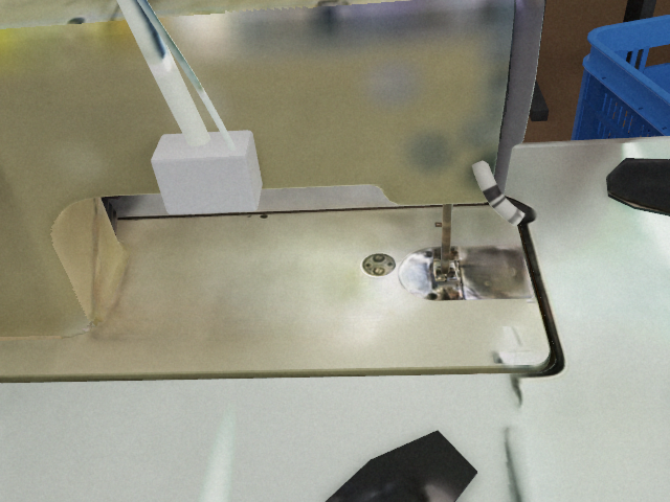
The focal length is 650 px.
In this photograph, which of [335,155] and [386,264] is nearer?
[335,155]

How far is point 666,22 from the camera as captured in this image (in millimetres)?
1142

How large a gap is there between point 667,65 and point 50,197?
3.807ft

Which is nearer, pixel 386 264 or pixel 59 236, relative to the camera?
pixel 59 236

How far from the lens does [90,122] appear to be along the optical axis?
0.369m

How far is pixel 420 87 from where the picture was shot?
0.345m

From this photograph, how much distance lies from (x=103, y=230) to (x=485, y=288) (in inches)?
11.74

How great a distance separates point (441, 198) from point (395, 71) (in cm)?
9.8

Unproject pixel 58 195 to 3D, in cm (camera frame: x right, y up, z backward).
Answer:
(-17.3, 3.5, -40.7)

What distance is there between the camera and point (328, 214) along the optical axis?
0.564m

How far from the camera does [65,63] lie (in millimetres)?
343

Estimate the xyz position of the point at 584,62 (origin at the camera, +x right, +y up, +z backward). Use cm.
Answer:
(43.6, 33.0, -113.7)

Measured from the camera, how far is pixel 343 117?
14.23 inches

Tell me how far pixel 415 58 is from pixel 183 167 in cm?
13.7

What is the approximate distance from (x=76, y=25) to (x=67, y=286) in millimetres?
195

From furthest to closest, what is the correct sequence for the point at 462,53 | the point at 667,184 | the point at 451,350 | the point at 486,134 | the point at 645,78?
the point at 645,78 > the point at 667,184 > the point at 451,350 > the point at 486,134 > the point at 462,53

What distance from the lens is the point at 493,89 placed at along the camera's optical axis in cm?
34.5

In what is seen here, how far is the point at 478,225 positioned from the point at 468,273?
0.059 meters

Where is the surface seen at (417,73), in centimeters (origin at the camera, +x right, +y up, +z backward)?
(4.3, 9.3, -34.0)

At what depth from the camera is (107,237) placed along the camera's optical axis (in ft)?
1.701

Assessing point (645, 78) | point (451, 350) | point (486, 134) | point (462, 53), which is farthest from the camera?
point (645, 78)

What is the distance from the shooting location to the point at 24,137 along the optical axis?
37.6cm

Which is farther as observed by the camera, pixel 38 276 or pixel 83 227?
pixel 83 227
